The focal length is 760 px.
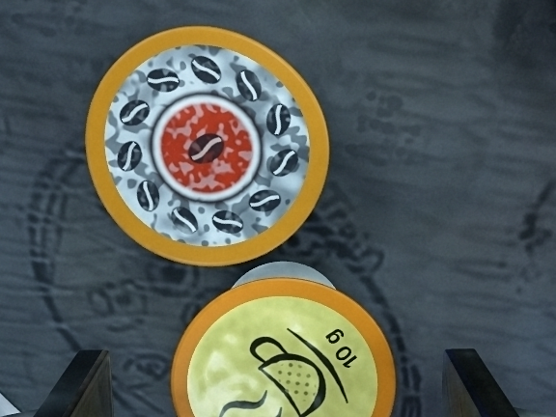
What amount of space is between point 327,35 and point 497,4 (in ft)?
0.146

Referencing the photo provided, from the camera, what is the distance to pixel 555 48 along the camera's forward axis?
198 mm

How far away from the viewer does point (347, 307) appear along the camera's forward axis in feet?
0.551

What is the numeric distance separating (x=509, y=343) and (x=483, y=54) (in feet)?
0.266

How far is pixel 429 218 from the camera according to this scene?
0.207 m

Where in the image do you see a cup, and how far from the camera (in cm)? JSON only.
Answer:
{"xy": [256, 136], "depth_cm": 15.9}

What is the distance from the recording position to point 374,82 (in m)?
0.200

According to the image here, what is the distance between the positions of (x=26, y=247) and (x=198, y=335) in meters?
0.068

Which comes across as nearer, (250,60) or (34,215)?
(250,60)

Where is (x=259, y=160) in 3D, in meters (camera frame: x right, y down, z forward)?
(-0.004, -0.010, 0.160)

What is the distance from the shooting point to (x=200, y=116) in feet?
0.520

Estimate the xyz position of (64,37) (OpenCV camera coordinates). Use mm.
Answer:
(-56, -45, 198)

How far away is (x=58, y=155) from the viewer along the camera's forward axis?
0.671ft

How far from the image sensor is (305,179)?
0.530ft

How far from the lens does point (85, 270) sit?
211 millimetres

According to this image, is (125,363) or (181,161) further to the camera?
(125,363)

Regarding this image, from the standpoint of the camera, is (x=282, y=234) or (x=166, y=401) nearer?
(x=282, y=234)
